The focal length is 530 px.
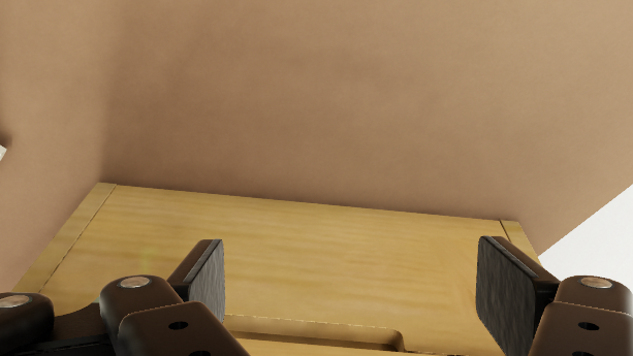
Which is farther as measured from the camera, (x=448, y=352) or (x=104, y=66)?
(x=104, y=66)

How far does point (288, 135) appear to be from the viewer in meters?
0.394

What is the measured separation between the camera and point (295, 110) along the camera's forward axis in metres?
0.384

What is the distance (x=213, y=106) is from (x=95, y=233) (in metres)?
0.120

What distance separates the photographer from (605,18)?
34.7 cm

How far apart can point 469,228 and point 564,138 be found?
9.6 centimetres

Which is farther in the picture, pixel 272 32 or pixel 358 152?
pixel 358 152

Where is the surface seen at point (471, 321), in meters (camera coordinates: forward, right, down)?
(0.317, 0.094, 0.087)

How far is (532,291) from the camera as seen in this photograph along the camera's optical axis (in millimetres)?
102

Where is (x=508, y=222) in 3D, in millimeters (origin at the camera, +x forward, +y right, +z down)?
(421, 154, 36)

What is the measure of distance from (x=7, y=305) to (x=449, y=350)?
256 mm

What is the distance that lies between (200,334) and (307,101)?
0.325 m

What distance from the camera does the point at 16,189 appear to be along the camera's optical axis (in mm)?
423

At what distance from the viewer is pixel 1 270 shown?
0.464 m

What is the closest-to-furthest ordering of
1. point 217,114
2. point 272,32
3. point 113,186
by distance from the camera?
point 272,32 < point 217,114 < point 113,186

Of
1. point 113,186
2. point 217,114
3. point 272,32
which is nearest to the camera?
point 272,32

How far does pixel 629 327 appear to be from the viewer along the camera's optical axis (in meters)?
0.066

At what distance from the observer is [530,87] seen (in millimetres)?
371

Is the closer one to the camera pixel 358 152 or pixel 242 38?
pixel 242 38

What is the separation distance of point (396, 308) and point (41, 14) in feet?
0.995

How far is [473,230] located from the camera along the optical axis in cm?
40.6

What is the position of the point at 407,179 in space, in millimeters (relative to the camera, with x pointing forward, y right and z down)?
(409, 71, 1)

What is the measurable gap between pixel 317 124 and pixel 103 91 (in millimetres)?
156
